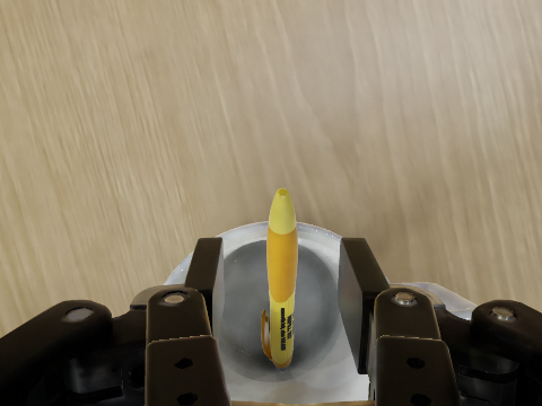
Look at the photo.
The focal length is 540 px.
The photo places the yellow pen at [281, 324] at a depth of 8.7 in.
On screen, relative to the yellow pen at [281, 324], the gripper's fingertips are higher.
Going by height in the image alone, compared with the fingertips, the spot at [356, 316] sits lower.
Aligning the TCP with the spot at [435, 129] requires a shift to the right.
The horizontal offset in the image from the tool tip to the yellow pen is 0.1 in to the right.
